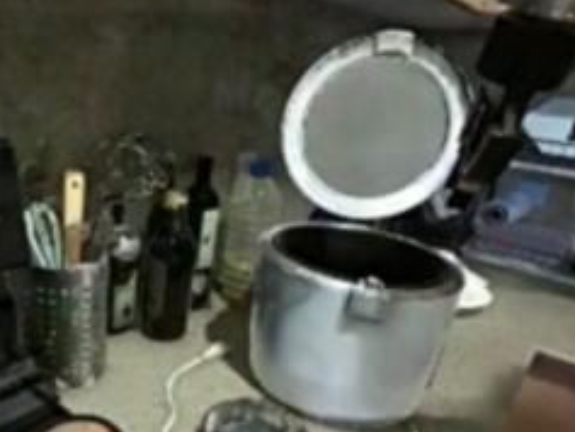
What is the depth value of point <403, 219>? Measure in cm. Reply in plain English.
Measured from the camera, point <403, 219> is 145.9 cm away.

Depth-wise, which is further back, the bottle @ <163, 277> or the shallow metal dish @ <241, 425>? Reply in plain English.
In terms of distance to the camera, between the bottle @ <163, 277> and the shallow metal dish @ <241, 425> the larger belongs to the bottle.

Guess how far the rice cooker @ <372, 348> is from the lens. Measure in cm. Reply in plain English.
The picture puts the rice cooker @ <372, 348> at a depth of 61.6 cm.

140 cm — is point <336, 171> closer than that to the camera? Write 1 for yes and 0 for no.
1

What's the camera depth reading for point <93, 35>? Measure in cm. Reply in plain English.
From the viewpoint of this photo, point <93, 35> is 69.0 cm away.

Work out how far point <144, 357> is from the camera's viewpoint. Measure in cm. Reply in plain English.
The range from the camera to point <144, 357> is 72.1 cm.

I'd like to know the distance between the bottle @ <163, 277> and the shallow metal dish @ <241, 425>. Measure in cm. Reply in plain English.
The bottle @ <163, 277> and the shallow metal dish @ <241, 425> sit about 25.7 cm from each other.

